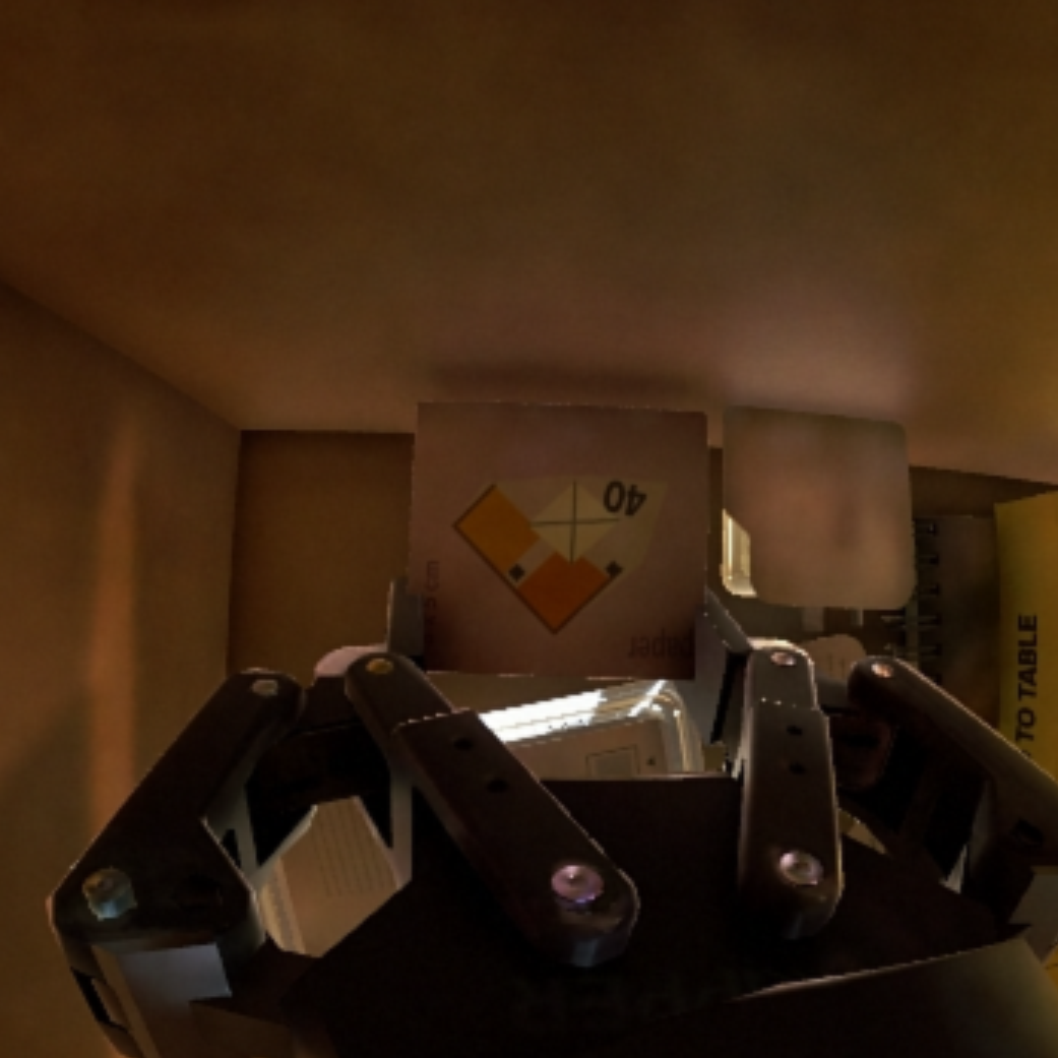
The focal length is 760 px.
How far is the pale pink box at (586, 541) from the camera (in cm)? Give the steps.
Real size ≈ 6.1 cm
Edges: (409, 537), (707, 544)
Apparent size = √((707 - 409)² + (544 - 537)²) = 298 px
Depth = focal length × real size / apparent size = 760 × 6.1 / 298 = 15.6 cm
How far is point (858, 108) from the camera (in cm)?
5.7
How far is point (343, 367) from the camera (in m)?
0.156
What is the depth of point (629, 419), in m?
0.150
